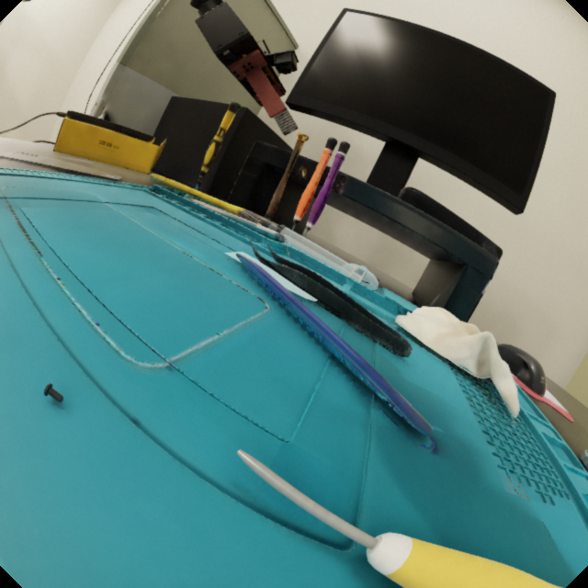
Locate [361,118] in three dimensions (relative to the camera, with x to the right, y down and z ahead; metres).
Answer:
(0.109, -0.284, 0.373)

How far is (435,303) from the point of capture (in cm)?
31.3

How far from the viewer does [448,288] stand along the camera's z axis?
0.29m

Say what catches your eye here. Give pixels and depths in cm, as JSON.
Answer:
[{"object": "white cloth", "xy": [471, 344], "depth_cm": 16.1}, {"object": "blue plastic spudger", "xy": [344, 349], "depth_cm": 9.8}, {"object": "orange screwdriver", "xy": [303, 201], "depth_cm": 27.7}, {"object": "black monitor", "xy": [385, 101], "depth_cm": 35.4}, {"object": "yellow screwdriver", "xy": [428, 569], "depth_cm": 2.2}, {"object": "yellow-handled brush", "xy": [241, 213], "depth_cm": 26.8}]

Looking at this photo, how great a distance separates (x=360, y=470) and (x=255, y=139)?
0.61 meters

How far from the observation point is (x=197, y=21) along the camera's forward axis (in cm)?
19.5

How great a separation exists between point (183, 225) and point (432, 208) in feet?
0.86

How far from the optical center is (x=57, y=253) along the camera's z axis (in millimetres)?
72

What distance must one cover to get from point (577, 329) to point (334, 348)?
114.0 cm

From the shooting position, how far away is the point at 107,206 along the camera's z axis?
0.15 m

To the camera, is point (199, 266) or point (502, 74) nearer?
point (199, 266)

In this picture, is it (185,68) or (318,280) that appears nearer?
(318,280)

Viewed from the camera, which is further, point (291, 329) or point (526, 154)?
point (526, 154)

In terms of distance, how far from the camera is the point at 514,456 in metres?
0.08

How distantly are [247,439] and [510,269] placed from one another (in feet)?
3.18

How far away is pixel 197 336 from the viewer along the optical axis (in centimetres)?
7.5

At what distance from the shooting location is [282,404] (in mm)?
65

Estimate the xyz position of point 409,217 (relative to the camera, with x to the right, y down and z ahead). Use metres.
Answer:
(0.123, -0.082, 0.269)
